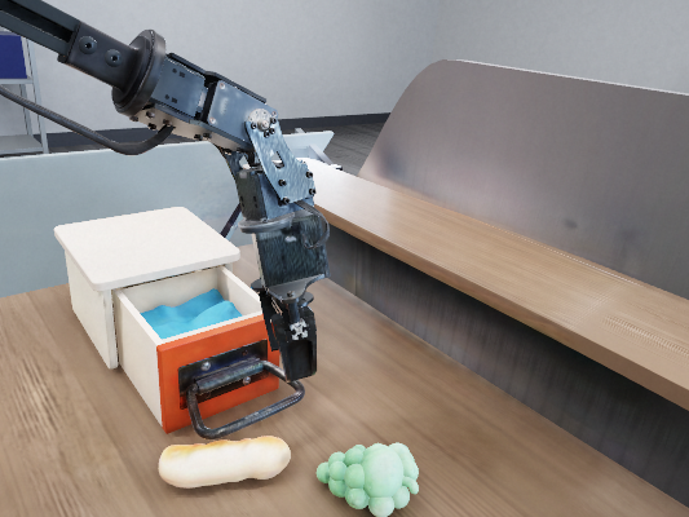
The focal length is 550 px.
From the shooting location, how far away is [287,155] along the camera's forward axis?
35.9cm

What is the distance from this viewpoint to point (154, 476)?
428 mm

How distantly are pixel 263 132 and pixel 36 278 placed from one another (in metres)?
0.930

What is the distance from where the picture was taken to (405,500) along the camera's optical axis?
410mm

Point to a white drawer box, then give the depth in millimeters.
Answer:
(115, 265), 523 millimeters

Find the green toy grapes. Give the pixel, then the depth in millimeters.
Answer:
(361, 467), 414 millimeters

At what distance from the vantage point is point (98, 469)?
42.9 centimetres

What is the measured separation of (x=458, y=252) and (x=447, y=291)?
8.70 inches

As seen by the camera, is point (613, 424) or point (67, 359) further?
point (613, 424)

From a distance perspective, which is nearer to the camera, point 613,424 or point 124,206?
point 613,424

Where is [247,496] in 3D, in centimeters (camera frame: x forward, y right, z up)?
(41.8, -7.4, -18.3)

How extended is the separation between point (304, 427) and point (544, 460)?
21.4 cm

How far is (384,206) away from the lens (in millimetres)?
681

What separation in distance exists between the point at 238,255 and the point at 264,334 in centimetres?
11.2

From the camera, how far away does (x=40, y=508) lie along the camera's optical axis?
393 mm

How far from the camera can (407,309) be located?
855 mm

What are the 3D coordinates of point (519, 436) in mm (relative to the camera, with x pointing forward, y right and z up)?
(508, 162, -165)

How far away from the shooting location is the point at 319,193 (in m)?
0.707

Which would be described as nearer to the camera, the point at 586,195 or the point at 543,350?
the point at 586,195

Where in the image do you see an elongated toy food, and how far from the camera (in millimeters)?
[259, 455], 425 millimeters
